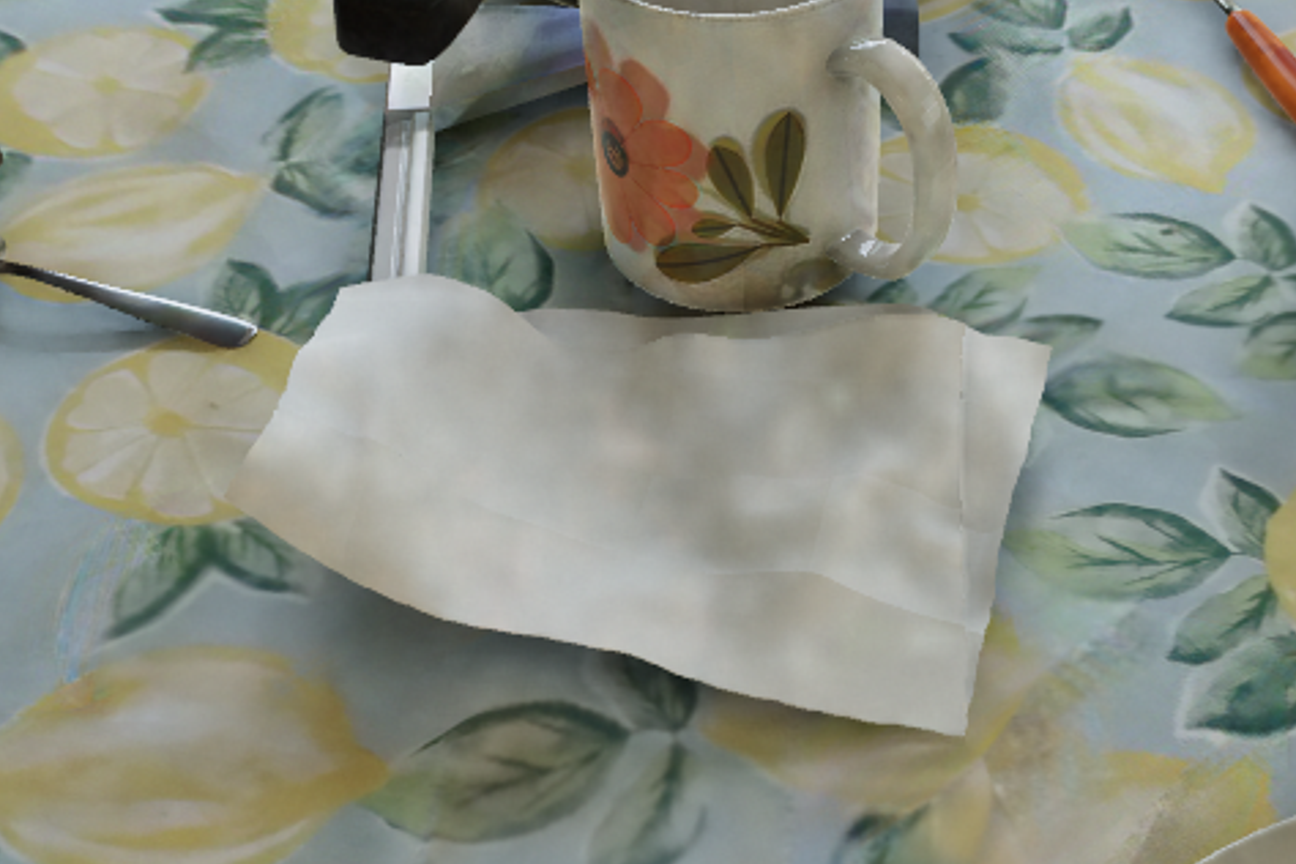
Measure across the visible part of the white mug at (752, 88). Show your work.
Real size ≈ 9.6 cm
Edge pixels: (590, 107), (926, 69)
Apparent size = sqrt((926 - 590)^2 + (107 - 69)^2) = 338 px
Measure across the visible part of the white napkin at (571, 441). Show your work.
Real size ≈ 17.9 cm
Edge pixels: (288, 377), (1000, 539)
Apparent size = sqrt((1000 - 288)^2 + (539 - 377)^2) = 730 px
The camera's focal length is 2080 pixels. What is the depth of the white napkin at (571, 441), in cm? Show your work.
Depth = focal length * real size / apparent size = 2080 * 17.9 / 730 = 51.0 cm
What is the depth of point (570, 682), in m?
0.49
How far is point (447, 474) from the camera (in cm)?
49.9
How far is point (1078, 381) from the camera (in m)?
0.58
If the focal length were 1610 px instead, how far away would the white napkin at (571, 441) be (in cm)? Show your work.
Depth = focal length * real size / apparent size = 1610 * 17.9 / 730 = 39.5 cm
